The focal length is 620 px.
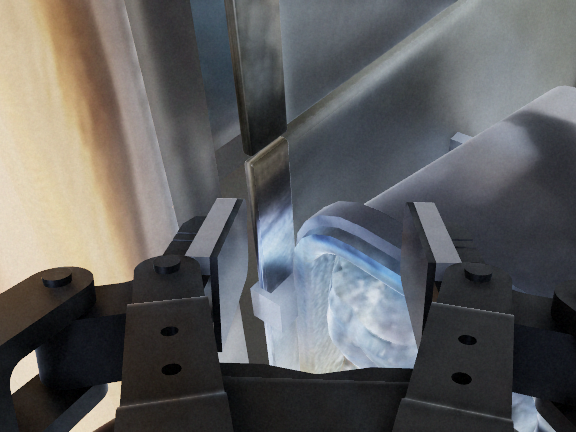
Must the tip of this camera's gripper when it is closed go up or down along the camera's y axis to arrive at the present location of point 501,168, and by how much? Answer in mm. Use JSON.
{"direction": "up", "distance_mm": 29}

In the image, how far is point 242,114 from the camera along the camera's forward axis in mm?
229

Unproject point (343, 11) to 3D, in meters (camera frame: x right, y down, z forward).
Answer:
(0.022, -0.083, 0.250)

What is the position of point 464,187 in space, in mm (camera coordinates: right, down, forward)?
(79, -13, 275)

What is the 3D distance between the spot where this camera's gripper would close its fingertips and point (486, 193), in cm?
14.3

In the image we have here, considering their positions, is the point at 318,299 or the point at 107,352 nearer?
the point at 107,352

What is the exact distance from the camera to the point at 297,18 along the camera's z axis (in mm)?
229

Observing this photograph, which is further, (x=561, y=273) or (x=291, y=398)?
(x=561, y=273)

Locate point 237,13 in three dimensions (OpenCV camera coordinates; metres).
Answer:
(-0.016, -0.066, 0.202)

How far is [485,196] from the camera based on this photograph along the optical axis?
27.0 centimetres

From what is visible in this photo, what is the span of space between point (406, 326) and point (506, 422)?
182mm

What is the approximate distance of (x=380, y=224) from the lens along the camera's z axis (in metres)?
0.243

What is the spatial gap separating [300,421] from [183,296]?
3.6cm

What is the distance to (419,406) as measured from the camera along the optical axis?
68mm

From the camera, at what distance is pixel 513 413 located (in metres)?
0.232

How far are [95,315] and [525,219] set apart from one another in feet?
0.656

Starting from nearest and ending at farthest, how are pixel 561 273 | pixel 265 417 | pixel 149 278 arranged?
1. pixel 265 417
2. pixel 149 278
3. pixel 561 273

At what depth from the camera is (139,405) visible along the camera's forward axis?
6.9 cm

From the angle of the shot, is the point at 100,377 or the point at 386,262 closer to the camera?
the point at 100,377

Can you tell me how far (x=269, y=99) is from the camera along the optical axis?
0.234m

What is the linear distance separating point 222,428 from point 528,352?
0.065 m

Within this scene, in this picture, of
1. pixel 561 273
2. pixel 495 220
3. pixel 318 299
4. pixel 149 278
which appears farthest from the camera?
pixel 318 299

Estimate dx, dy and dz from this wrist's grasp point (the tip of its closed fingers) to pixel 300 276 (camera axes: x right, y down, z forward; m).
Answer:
(-0.003, 0.020, 0.128)

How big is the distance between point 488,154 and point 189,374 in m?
0.250

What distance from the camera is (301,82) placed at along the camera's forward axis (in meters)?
0.247

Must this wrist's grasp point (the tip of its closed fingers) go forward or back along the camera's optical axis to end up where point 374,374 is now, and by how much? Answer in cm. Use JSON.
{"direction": "back", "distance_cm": 6.6}

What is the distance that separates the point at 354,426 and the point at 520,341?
0.145 feet
